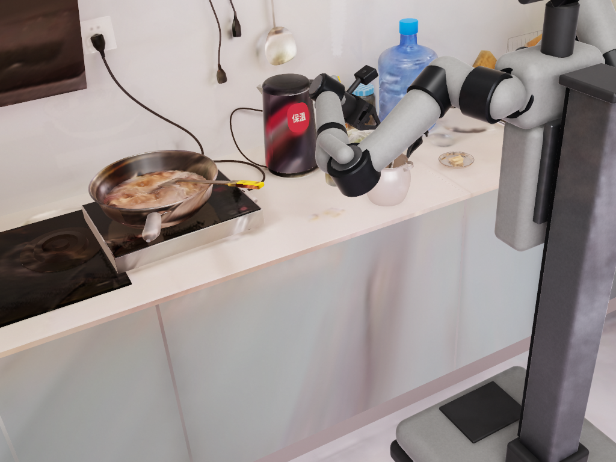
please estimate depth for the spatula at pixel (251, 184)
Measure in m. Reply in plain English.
The camera is 1.56 m from the spatula at pixel (251, 184).

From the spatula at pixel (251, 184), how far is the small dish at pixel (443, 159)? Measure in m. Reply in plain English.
Roughly 0.68 m.

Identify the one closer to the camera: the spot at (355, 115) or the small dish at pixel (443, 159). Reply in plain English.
That's the spot at (355, 115).

